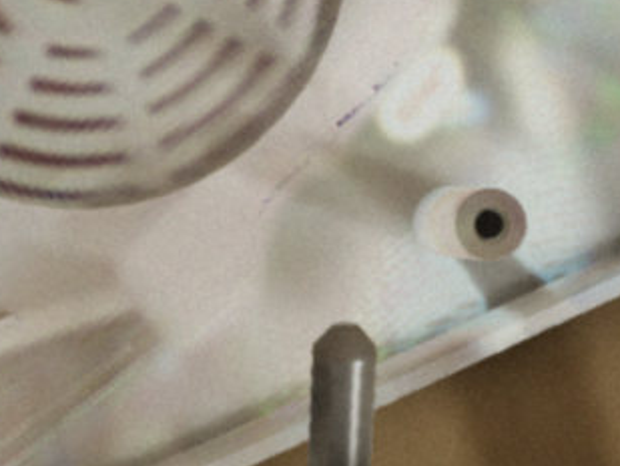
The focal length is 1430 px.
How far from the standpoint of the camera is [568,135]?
199 mm

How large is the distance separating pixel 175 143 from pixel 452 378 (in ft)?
0.19

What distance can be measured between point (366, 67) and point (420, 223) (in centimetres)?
2.3

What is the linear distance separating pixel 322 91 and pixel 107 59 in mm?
30

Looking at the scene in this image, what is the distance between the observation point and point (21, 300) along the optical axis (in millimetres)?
194

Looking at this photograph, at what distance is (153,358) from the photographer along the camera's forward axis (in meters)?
0.20

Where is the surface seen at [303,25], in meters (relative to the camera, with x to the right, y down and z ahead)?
(-0.001, -0.029, 0.199)

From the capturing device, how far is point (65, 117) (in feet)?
0.65

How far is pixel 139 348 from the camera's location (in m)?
0.20

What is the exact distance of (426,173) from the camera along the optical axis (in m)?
0.20

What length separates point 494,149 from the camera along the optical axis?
7.80 inches

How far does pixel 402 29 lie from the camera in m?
0.20

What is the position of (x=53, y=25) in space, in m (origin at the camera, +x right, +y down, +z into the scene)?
(-0.036, -0.029, 0.197)

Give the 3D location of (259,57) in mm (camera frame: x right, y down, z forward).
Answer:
(-7, -24, 199)

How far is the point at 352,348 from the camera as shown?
84 millimetres

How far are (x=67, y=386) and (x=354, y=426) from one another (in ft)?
0.38
